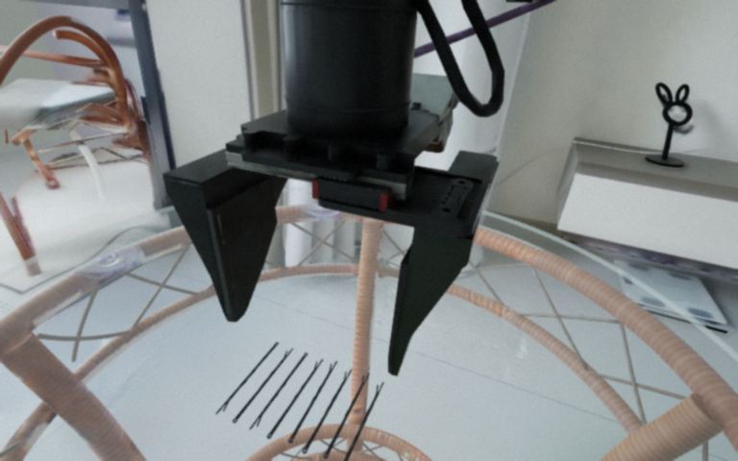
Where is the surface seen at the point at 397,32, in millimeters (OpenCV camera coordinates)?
(11, -76, 154)

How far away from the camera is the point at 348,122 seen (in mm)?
163

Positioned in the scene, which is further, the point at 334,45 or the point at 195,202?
the point at 195,202

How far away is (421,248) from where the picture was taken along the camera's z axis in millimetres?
148

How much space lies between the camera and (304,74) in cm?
15.9

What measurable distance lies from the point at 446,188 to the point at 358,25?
0.229 ft

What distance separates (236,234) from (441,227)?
0.11 m

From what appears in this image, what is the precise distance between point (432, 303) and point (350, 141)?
72mm

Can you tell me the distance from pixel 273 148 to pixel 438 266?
82 mm

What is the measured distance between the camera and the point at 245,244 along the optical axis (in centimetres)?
20.9

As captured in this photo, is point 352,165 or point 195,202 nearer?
point 352,165

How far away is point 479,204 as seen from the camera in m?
0.15

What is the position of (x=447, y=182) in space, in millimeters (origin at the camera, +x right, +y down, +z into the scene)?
(34, -21, 175)

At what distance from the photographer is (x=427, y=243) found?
147 mm

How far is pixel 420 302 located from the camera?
0.524ft

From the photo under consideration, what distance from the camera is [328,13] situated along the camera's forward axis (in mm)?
145
